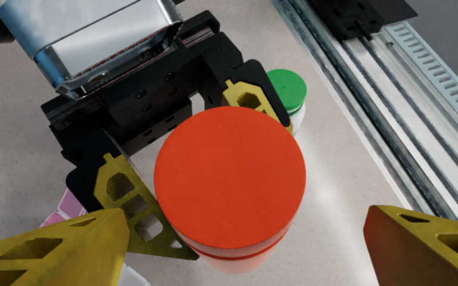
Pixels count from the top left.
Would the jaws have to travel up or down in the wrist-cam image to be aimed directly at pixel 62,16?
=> Up.
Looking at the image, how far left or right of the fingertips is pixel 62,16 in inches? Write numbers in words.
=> Left: two inches.
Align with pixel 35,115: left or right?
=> Left.
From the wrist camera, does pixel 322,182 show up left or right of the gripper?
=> Right.
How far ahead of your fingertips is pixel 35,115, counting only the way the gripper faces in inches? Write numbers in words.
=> Nine inches.
